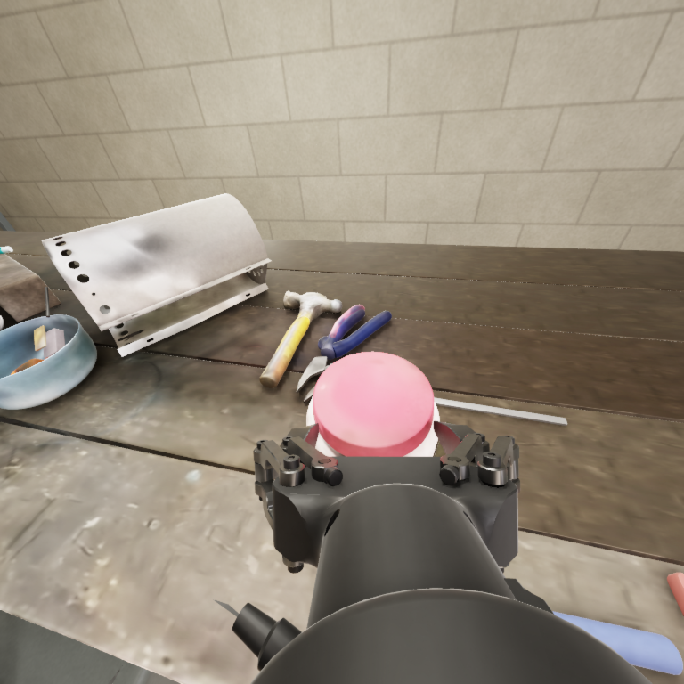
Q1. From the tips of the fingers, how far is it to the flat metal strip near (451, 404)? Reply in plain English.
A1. About 17.2 centimeters.

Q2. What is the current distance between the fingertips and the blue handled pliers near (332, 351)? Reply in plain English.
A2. 20.6 centimeters.

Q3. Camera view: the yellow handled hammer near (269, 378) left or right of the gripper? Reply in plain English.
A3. The yellow handled hammer near (269, 378)? left.

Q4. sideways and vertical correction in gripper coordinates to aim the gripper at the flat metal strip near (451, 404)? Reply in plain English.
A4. The alignment correction needed for the flat metal strip near (451, 404) in the gripper's frame is 10.2 centimeters to the right and 1.5 centimeters down.

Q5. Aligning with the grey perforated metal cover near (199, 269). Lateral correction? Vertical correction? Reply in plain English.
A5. Roughly 26.2 centimeters to the left and 17.3 centimeters up.

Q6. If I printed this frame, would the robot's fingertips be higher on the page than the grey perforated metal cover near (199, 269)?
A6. No.

